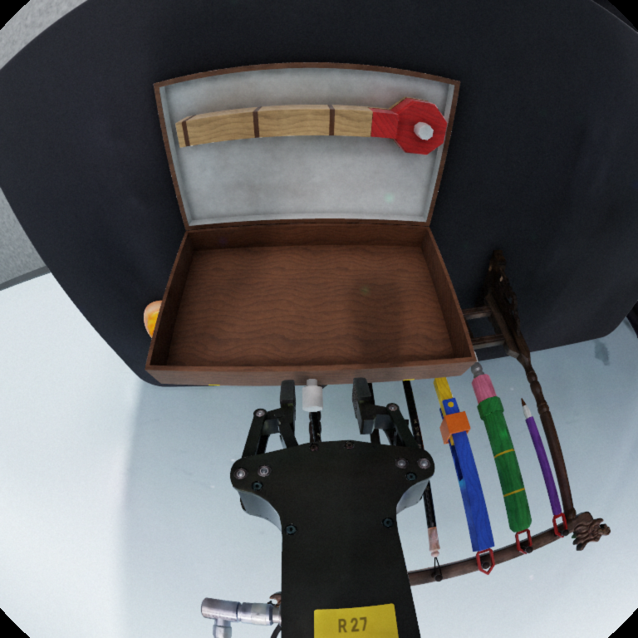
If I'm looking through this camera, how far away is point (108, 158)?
22.4 cm
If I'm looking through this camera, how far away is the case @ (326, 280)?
28.6 cm
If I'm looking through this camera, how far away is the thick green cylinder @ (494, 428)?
23.5 cm
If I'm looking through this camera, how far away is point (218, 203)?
27.7 cm
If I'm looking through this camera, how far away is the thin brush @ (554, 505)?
17.1 cm
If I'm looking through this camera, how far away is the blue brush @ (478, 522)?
17.8 cm
